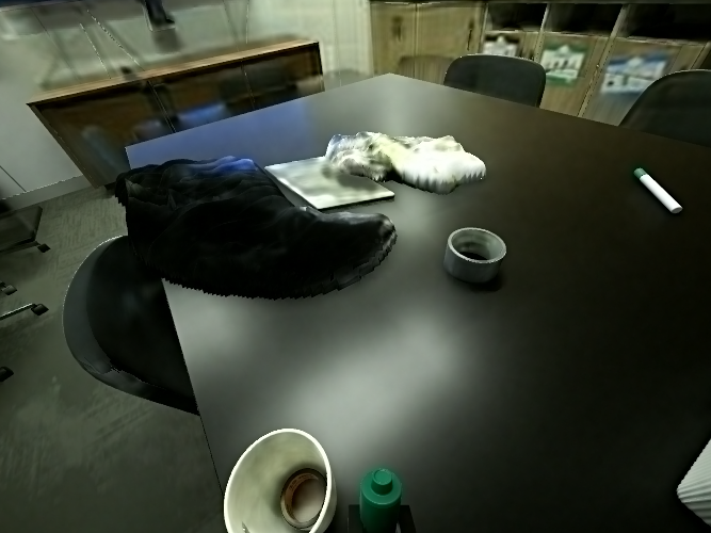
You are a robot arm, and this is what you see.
Q: How far forward, along the gripper's axis, is the tape roll at column 468, row 275 from the tips of the jaws, in millimetres?
A: 317 mm
Q: How far is the tape roll at column 468, row 275 displaced sideways from the gripper fingers, in millimetres?
A: right: 171 mm
Q: How far are the gripper fingertips from the small tape roll at column 289, row 516, in millimetres?
A: 178 mm
Q: What's the tool-frame vertical offset between the gripper's line and the tape roll at column 468, row 275, in millimetres?
A: up: 157 mm
